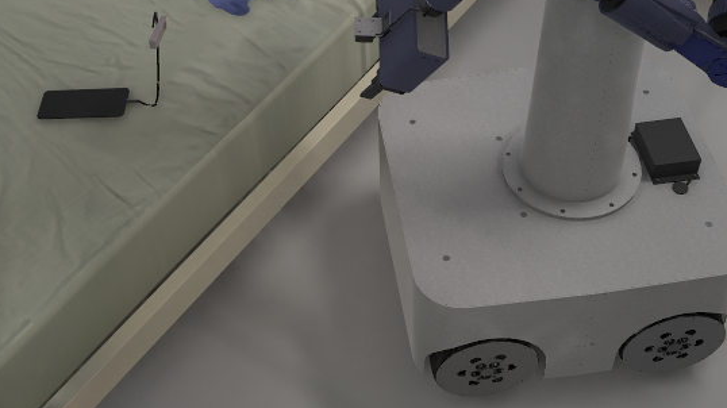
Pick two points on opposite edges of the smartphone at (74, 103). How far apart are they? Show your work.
Physical size ≈ 15.4 cm
Edges: (40, 105), (125, 102)
Size in pixels = √((125 - 40)² + (105 - 102)²) = 85 px
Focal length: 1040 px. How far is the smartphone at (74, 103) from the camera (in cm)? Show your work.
Depth = focal length × physical size / size in pixels = 1040 × 15.4 / 85 = 188.4 cm
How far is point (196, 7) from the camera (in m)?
2.036
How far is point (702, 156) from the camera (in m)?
1.915
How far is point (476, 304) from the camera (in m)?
1.735
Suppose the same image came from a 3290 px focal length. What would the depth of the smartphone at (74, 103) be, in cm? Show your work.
Depth = focal length × physical size / size in pixels = 3290 × 15.4 / 85 = 596.1 cm
